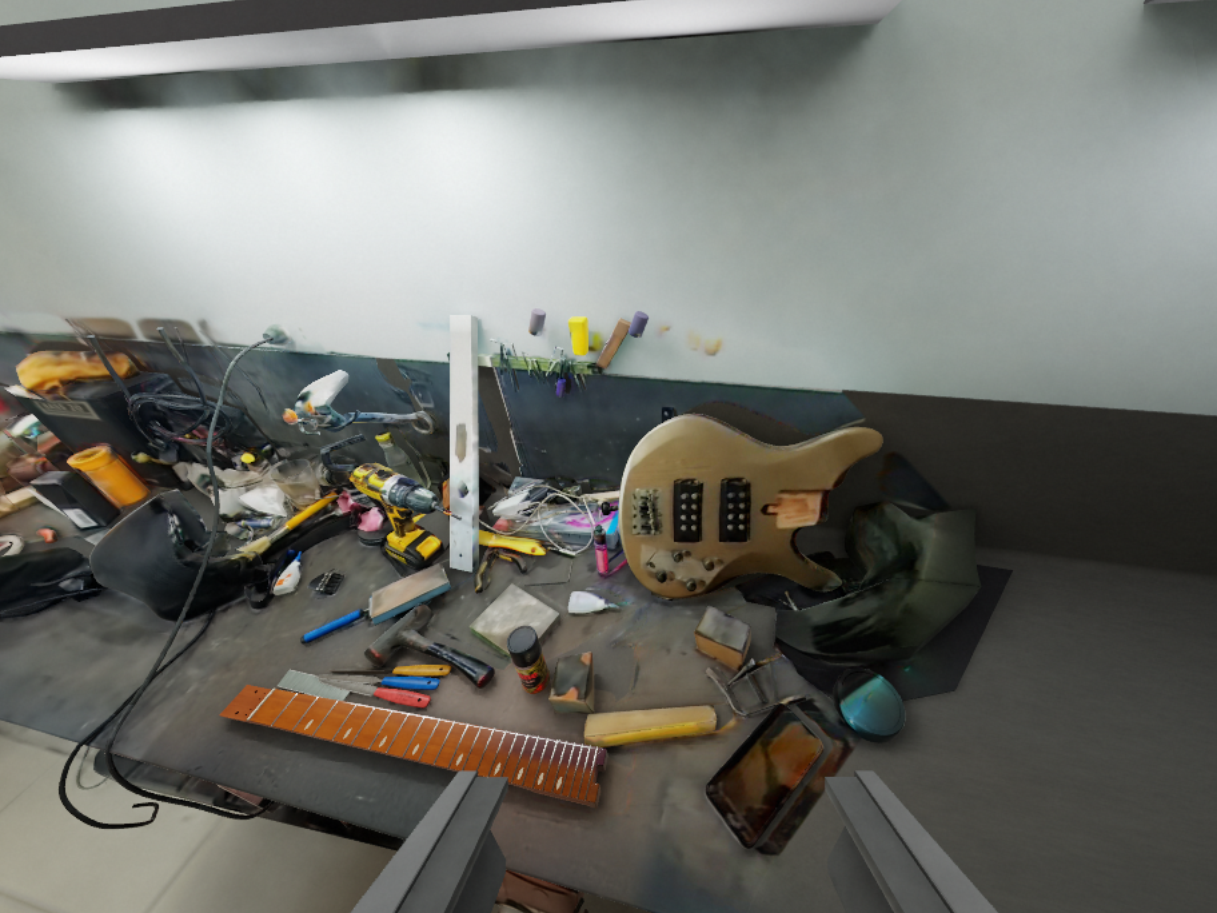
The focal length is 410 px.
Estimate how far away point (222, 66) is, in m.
0.554
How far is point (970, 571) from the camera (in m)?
0.687
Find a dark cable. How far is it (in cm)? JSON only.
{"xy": [110, 762], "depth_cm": 56.8}
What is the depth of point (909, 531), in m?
0.728
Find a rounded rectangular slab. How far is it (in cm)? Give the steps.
Location: (774, 752)
Edges: (723, 822), (807, 727)
Apparent size = √((807 − 723)² + (822 − 727)²) = 127 px
Physical size ≈ 16.0 cm
Depth = focal length × physical size / apparent size = 410 × 16.0 / 127 = 51.7 cm
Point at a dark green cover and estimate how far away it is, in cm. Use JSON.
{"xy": [896, 573], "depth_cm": 69.1}
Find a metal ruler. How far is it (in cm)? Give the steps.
Location: (466, 549)
Edges: (464, 315), (464, 569)
Apparent size = 569 − 315 = 254 px
Physical size ≈ 47.4 cm
Depth = focal length × physical size / apparent size = 410 × 47.4 / 254 = 76.5 cm
